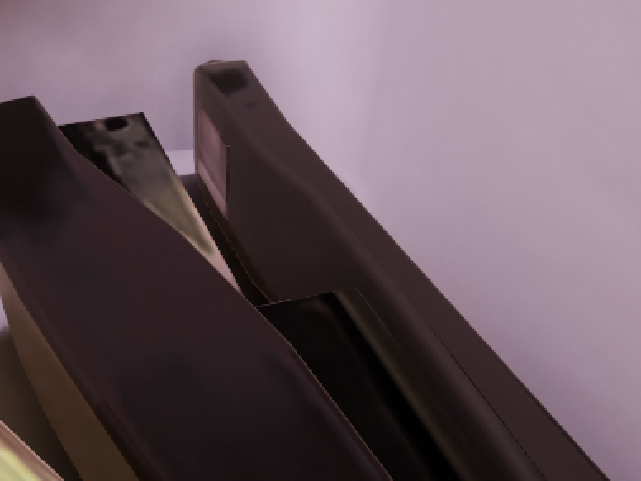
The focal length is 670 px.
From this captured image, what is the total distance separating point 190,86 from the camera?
0.140m

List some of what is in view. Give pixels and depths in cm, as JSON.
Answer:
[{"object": "black stapler", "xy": [417, 452], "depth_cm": 7.0}]

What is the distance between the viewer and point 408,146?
120 mm

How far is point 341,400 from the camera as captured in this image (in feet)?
0.239

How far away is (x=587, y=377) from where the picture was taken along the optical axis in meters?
0.083

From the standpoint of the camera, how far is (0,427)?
4.3cm

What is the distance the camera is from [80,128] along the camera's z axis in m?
0.110

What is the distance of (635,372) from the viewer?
76 millimetres

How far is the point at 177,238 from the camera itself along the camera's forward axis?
0.273 ft
